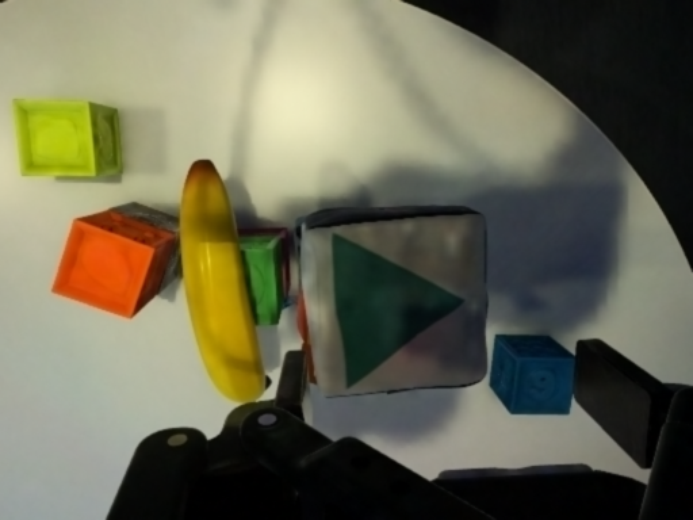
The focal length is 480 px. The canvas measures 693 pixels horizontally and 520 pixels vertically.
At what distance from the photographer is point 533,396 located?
1.383 ft

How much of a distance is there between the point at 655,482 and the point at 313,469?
57 millimetres

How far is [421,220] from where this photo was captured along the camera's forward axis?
198 mm

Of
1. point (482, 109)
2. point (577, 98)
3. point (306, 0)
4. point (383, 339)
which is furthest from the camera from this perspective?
point (577, 98)

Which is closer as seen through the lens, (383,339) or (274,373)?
(383,339)

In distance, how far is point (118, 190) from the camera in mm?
412

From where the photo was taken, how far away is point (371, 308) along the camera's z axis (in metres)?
0.200

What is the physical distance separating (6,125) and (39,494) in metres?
0.348

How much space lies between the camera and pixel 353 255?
0.196 meters

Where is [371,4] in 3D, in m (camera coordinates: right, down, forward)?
(0.021, -0.210, 0.394)

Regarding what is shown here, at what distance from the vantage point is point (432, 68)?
408 mm

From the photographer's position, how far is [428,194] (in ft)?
1.411

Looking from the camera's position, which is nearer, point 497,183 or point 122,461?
point 497,183

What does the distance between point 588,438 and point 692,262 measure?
1.017 meters

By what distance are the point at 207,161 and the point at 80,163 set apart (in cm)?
12.5

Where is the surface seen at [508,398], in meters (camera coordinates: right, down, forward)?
(0.147, 0.126, 0.435)

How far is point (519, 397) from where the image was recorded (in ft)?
1.383
